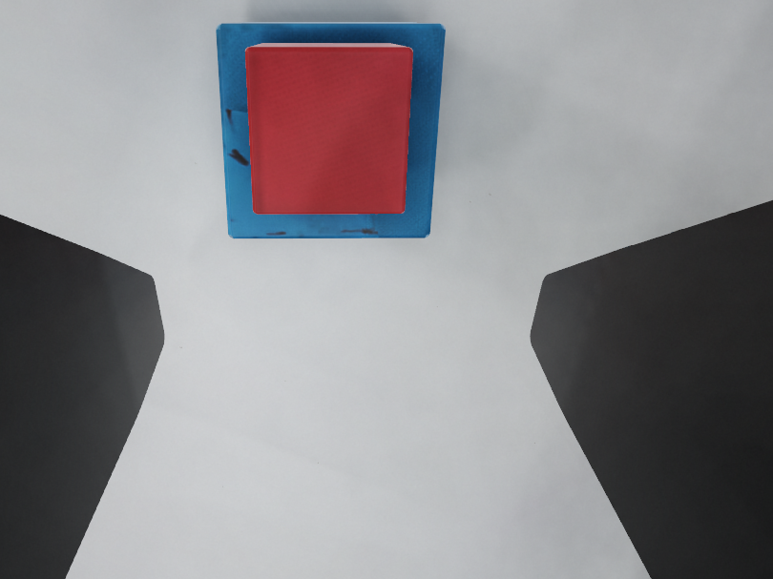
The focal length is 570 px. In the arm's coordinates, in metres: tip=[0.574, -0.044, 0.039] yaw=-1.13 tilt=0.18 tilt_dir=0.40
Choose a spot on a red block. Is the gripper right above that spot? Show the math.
Red block: at (331, 143)
Where the gripper would land: (337, 191)
Offset right in the image ≈ -0.002 m
Offset up in the image ≈ 0.017 m
Image right, in the arm's axes = (cos(yaw), sin(yaw)) = (cos(-1.13), sin(-1.13)) = (0.427, -0.904)
Image up, in the arm's axes = (-sin(yaw), cos(yaw)) = (0.904, 0.427)
Move = offset right × image right + offset up × image up = -0.002 × (0.427, -0.904) + 0.017 × (0.904, 0.427) = (0.015, 0.009) m
Target = tip + move = (0.574, -0.044) + (0.015, 0.009) = (0.589, -0.035) m
Distance to move = √(0.015² + 0.009²) = 0.017 m
Lined up (within 0.02 m)? 0.017 < 0.02, so yes
